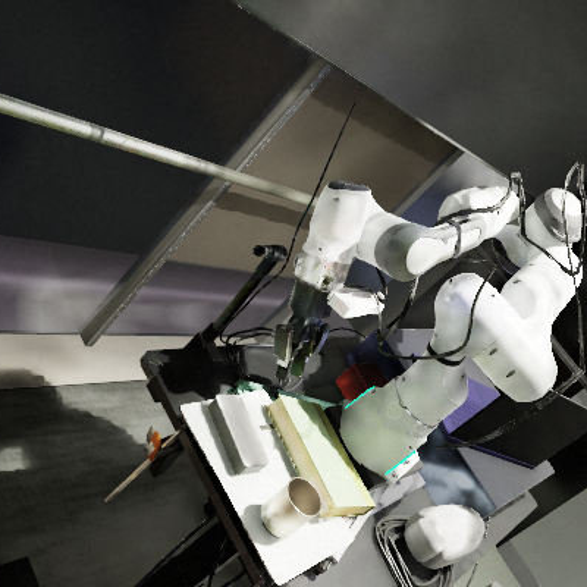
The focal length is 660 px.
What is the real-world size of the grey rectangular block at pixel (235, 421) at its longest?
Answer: Estimated 5.2 inches.
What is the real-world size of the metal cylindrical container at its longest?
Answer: Estimated 3.6 inches.
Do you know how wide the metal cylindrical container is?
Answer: Probably around 2.3 inches.
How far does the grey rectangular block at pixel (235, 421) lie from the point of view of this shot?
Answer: Its depth is about 40.0 inches.
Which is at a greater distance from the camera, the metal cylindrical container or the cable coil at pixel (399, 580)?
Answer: The cable coil is the more distant one.
